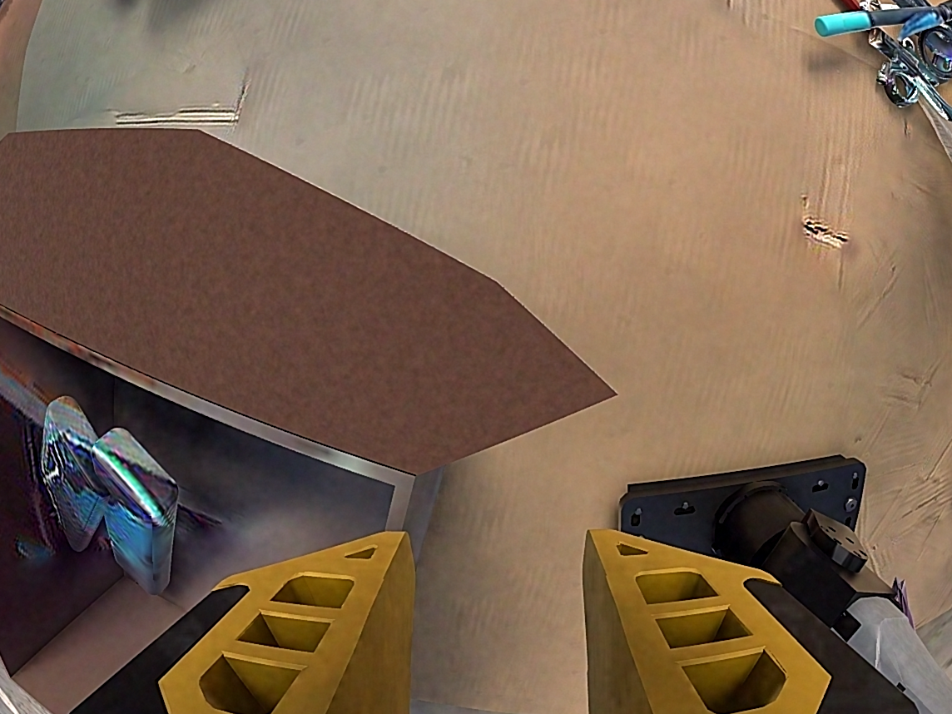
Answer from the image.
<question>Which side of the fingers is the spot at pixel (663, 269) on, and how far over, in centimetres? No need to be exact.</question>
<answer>11 centimetres to the right.</answer>
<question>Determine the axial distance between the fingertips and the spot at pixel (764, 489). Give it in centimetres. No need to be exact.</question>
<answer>Roughly 16 centimetres.</answer>
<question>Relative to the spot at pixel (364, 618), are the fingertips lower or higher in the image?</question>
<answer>Higher.</answer>
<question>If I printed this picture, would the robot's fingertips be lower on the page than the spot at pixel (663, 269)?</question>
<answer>Yes.</answer>
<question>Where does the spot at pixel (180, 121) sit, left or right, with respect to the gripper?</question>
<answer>Left.</answer>
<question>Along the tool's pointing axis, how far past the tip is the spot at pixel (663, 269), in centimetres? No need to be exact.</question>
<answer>Roughly 24 centimetres.</answer>
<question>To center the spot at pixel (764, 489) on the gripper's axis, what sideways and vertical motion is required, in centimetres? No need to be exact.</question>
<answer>18 centimetres to the right / 13 centimetres down.</answer>
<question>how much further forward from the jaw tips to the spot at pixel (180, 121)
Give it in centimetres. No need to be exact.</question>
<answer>Roughly 28 centimetres.</answer>
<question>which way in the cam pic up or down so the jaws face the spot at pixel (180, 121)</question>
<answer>Up.</answer>
